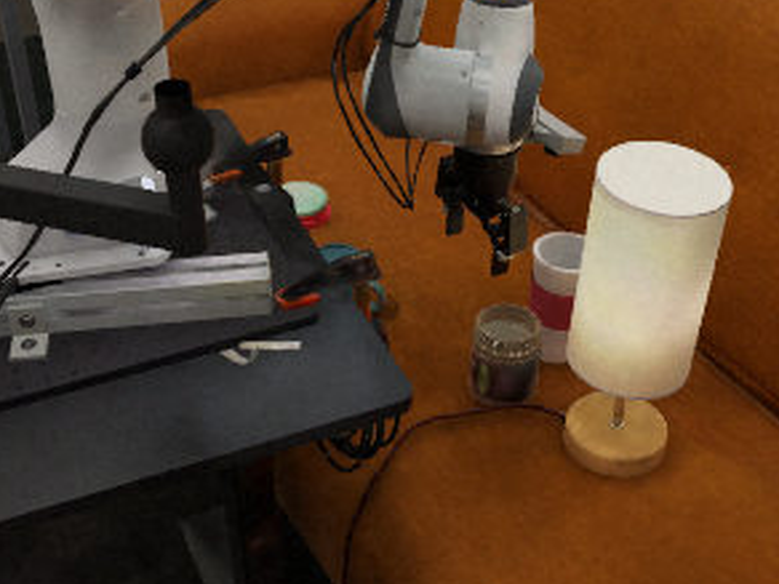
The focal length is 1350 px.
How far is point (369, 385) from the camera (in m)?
1.249
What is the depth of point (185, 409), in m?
1.230
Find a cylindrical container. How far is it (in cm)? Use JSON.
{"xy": [505, 334], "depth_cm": 170.3}
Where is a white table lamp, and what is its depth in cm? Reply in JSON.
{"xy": [636, 190], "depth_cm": 149.7}
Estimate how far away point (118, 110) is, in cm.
123.1
